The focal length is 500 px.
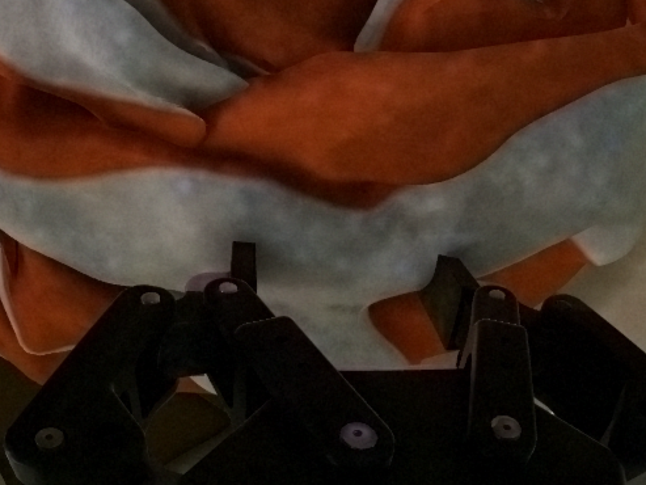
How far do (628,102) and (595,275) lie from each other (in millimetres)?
159

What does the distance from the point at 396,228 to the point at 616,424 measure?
8.9 centimetres

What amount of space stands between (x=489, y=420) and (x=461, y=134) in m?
0.078

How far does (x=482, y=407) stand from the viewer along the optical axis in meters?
0.080

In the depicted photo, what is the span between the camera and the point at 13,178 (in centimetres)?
15.0

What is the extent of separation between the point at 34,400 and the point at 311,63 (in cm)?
11.4

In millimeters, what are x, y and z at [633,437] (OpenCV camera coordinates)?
(65, 39, 83)

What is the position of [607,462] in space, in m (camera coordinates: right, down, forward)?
(0.053, 0.040, 0.075)

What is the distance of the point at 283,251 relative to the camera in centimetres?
15.3

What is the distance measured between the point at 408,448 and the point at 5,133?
0.164 m

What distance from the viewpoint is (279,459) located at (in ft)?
0.240

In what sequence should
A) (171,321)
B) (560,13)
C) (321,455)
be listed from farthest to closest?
(560,13)
(171,321)
(321,455)

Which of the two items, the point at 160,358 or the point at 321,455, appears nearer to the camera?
the point at 321,455

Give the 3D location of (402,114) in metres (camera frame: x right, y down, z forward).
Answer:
(0.022, -0.034, 0.129)

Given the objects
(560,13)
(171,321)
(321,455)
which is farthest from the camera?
(560,13)

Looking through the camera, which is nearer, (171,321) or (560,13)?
(171,321)

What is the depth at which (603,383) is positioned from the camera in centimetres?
10.5

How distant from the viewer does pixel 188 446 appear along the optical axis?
0.448 meters

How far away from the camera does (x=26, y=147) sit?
5.82 inches

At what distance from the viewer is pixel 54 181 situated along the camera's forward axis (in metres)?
0.154

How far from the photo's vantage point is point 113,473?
0.066m

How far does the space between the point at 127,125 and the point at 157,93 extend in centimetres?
2.6
